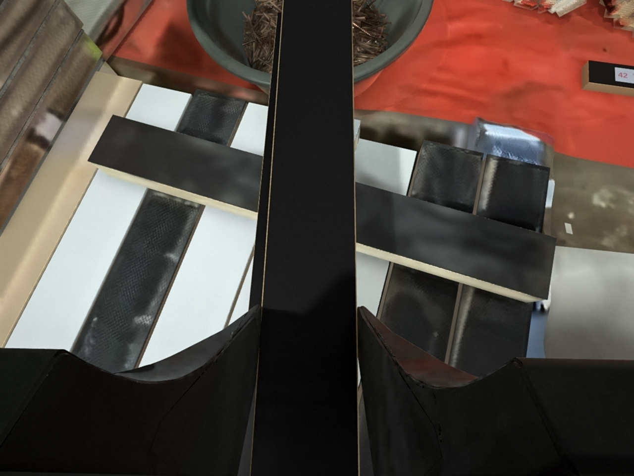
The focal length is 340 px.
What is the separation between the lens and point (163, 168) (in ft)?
0.755

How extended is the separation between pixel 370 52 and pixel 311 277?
46.0 cm

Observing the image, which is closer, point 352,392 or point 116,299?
point 352,392

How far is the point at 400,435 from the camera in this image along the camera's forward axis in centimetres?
7.8

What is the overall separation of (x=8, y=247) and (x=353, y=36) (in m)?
0.471

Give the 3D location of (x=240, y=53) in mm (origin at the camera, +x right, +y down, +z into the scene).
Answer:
(-115, -278, 514)

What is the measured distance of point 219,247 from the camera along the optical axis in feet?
0.782

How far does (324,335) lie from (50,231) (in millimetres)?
230

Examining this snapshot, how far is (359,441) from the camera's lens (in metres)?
0.201

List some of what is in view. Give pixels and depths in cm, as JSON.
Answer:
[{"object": "black wooden slat", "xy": [325, 355], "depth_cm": 13.5}, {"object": "dark grey slat", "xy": [490, 253], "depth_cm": 20.3}]

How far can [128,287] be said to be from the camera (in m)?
0.234

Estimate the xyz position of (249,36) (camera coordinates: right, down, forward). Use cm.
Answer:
(-10.2, -30.5, 51.7)

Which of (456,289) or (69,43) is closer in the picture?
(456,289)

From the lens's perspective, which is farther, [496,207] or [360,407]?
[496,207]

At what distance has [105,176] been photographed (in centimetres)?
25.8

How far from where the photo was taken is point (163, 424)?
0.061 meters

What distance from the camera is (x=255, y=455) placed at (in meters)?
0.125

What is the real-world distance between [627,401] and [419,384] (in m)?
0.037
